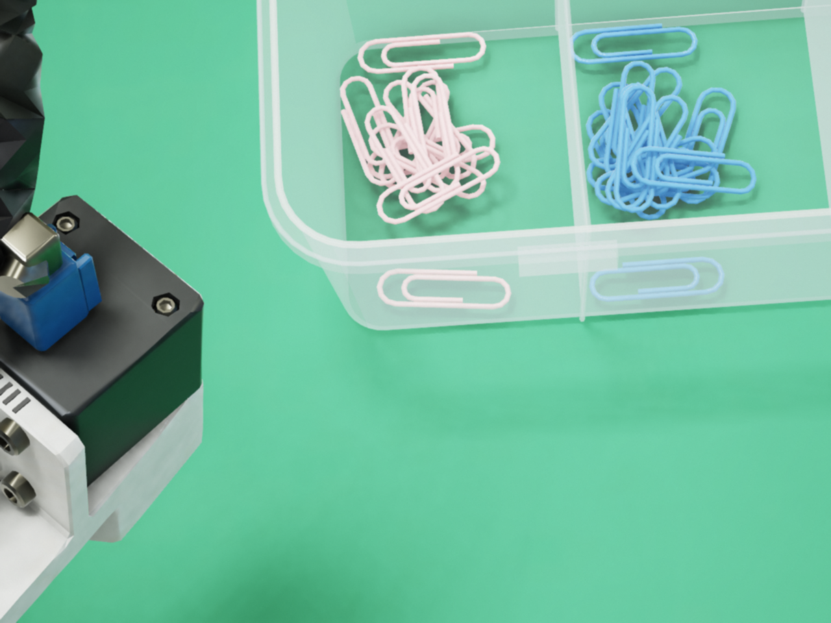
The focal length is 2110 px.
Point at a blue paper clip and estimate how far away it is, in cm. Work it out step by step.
Location: (648, 52)
Endpoints: (590, 46), (696, 38)
Span in pixels = sqrt((696 - 590)^2 + (46 - 38)^2) = 106 px
Physical span: about 2.3 cm
Distance from the camera = focal length * physical span / span in pixels = 2110 * 2.3 / 106 = 45.8 cm
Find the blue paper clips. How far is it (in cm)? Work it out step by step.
Location: (645, 150)
Endpoints: (588, 155), (734, 115)
Span in pixels = sqrt((734 - 588)^2 + (155 - 115)^2) = 151 px
Physical span: about 3.3 cm
Distance from the camera = focal length * physical span / span in pixels = 2110 * 3.3 / 151 = 46.1 cm
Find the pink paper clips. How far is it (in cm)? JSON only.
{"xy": [420, 142], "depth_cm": 45.0}
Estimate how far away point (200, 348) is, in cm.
32.5
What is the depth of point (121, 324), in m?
0.312
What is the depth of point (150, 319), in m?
0.313
